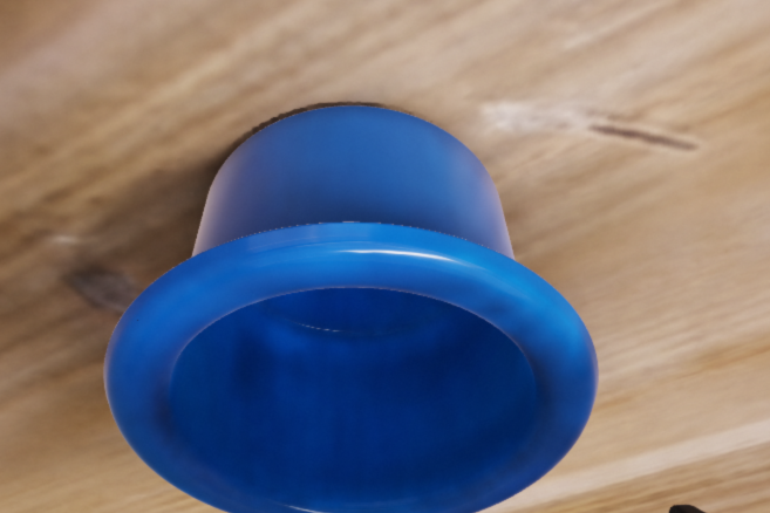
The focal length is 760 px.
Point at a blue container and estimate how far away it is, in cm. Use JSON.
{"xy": [377, 376], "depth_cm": 16.4}
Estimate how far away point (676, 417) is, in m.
0.21
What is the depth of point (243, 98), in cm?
13.2
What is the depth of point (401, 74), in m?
0.13
